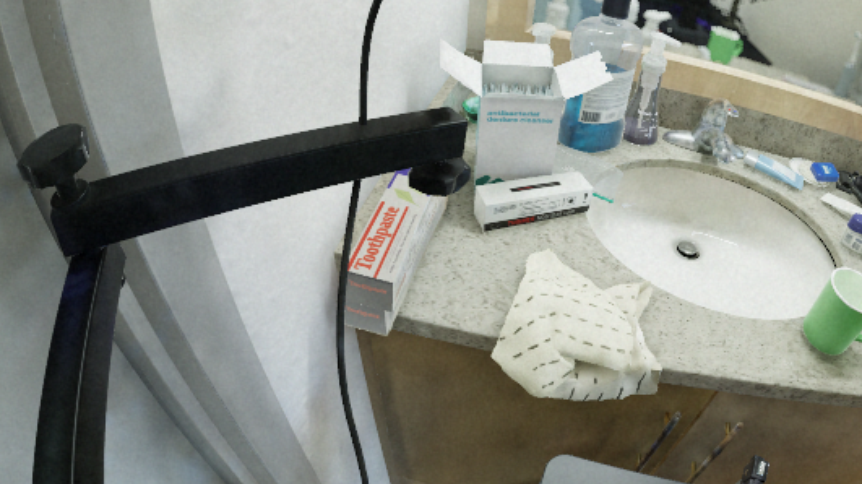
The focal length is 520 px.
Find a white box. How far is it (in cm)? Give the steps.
Pixel: (565, 194)
Edge pixels: (474, 209), (592, 190)
Size in the image = √((592 − 474)² + (209 − 190)²) = 120 px
True size ≈ 16.0 cm
Distance = focal length × true size / size in the image = 520 × 16.0 / 120 = 69.3 cm
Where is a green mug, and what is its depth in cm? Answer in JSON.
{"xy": [857, 306], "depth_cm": 54.0}
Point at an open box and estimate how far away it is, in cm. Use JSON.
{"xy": [526, 143], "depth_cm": 65.9}
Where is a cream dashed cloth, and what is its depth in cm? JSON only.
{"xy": [560, 333], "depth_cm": 49.1}
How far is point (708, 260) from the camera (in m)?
0.873
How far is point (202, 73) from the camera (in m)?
0.257
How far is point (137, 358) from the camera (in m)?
0.281
